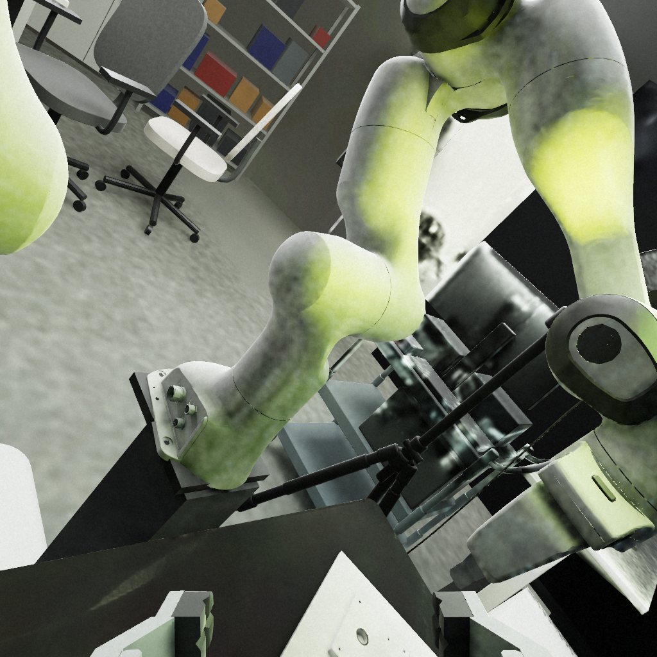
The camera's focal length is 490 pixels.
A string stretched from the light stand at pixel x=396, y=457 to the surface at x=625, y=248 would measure 593 millimetres.
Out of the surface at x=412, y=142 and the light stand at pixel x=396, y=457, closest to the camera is the surface at x=412, y=142.
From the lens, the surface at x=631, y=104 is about 453 millimetres away.
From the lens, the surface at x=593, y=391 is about 392 millimetres away.
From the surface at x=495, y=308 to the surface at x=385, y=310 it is 1287 millimetres.
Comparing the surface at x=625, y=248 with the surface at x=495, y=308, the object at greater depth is the surface at x=495, y=308.
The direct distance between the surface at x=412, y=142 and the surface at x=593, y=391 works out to 348 millimetres.
